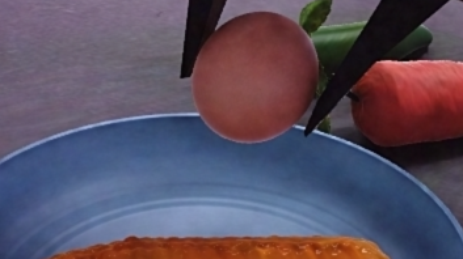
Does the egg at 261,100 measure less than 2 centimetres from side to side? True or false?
false

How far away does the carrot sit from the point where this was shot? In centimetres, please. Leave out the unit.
60.9

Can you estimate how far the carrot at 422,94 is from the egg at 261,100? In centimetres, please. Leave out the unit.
16.5

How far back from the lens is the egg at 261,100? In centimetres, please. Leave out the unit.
45.4

